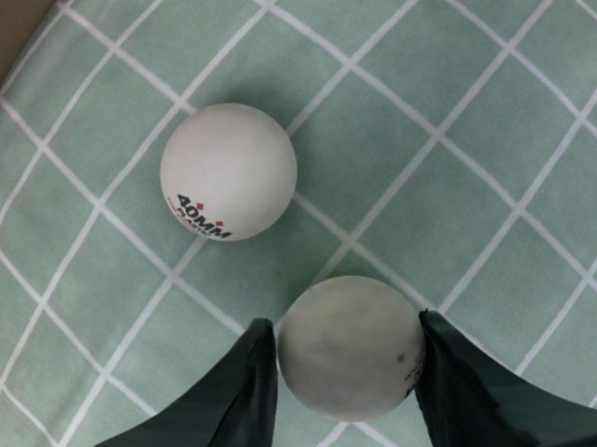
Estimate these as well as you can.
In camera coordinates, the white table tennis ball at pixel (372, 359) has a depth of 9.2 cm.
Pixel (174, 357) is at a depth of 14.3 cm.
Measured from the camera, pixel (539, 372) is 13.4 cm away.
The distance of the white table tennis ball at pixel (372, 359) from pixel (366, 327) is about 0.7 cm.
Pixel (201, 88) and pixel (509, 407) differ in depth, and the closer of them is pixel (509, 407).
In this image, the depth of pixel (415, 264) is roughly 13.9 cm.
